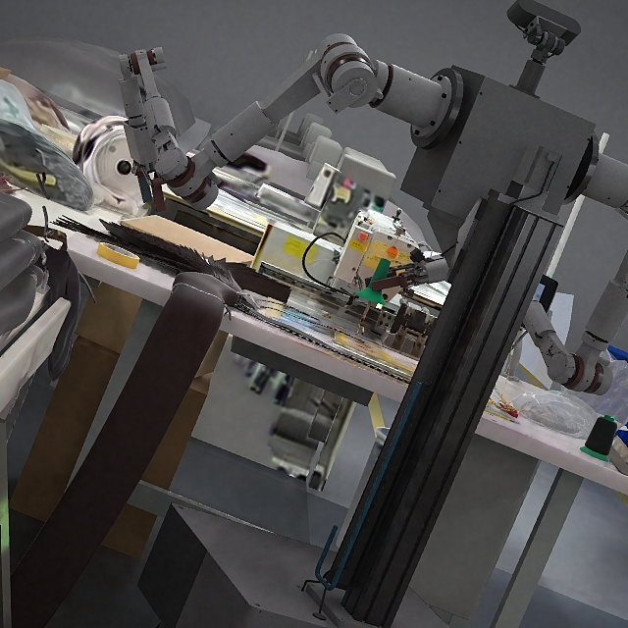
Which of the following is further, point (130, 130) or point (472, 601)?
point (472, 601)

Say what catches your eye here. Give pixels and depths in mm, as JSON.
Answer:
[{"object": "green thread cone", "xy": [383, 270], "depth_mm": 4159}, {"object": "black thread cone", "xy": [604, 427], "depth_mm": 4181}, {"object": "clear jig template", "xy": [350, 343], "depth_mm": 4280}, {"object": "yellow tape roll", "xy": [124, 258], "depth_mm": 4091}]

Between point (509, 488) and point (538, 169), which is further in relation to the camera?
point (509, 488)

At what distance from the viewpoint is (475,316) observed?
3.662m

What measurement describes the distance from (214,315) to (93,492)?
435 millimetres

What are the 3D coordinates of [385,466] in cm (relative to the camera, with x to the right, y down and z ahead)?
(13.6, 29.2, 368.1)

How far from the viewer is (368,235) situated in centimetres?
435.0

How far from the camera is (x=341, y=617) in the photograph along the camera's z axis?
3.685 meters

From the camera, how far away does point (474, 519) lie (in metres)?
4.539

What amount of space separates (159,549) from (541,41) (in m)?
1.313

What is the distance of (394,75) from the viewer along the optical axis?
3.715 meters

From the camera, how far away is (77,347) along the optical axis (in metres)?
4.922

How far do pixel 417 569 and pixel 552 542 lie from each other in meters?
0.367

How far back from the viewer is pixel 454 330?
12.116 ft

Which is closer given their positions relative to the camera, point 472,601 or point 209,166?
point 209,166

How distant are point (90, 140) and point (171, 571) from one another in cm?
197.2

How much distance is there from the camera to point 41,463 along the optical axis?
4.960 metres

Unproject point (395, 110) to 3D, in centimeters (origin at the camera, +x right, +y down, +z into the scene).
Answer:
(15.9, -39.6, 373.9)
